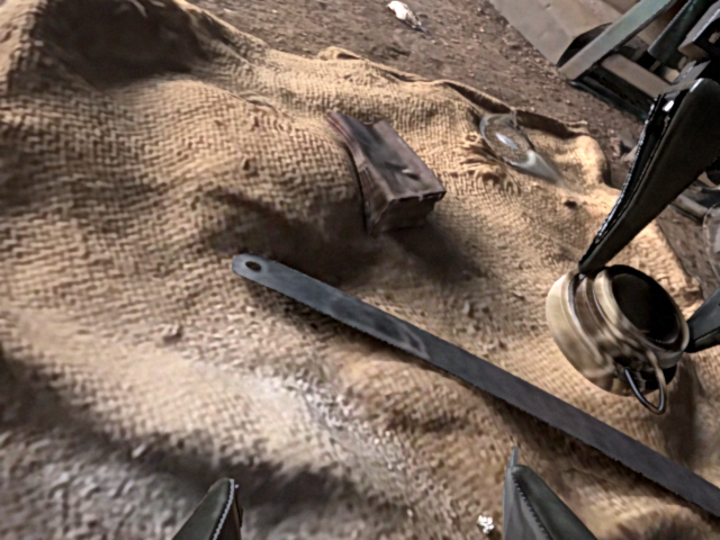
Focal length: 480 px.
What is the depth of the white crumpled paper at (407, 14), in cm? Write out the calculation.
Real span ≈ 4.9 cm
Opposite edges: (391, 2), (420, 24)
Span in the image = sqrt((420 - 391)^2 + (24 - 2)^2) = 36 px
Distance from the camera = focal length * real span / span in the image = 480 * 4.9 / 36 = 65.3 cm
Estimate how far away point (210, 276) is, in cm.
25.9
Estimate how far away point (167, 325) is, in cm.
23.3
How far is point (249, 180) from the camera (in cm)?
27.5
